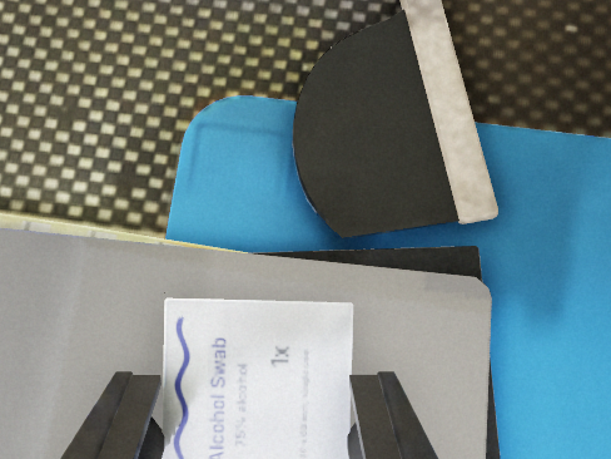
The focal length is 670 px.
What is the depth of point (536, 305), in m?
0.210
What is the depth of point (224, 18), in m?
0.236
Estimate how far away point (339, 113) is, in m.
0.219
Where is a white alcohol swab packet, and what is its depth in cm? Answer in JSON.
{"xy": [249, 430], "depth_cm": 18.3}
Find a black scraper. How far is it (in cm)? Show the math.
Position in the image: (373, 99)
Edges: (293, 150), (469, 102)
Size in the image = sqrt((469 - 293)**2 + (150 - 102)**2) = 182 px
Actual size ~ 6.0 cm
Depth = focal length * actual size / size in the image = 670 * 6.0 / 182 = 22.1 cm
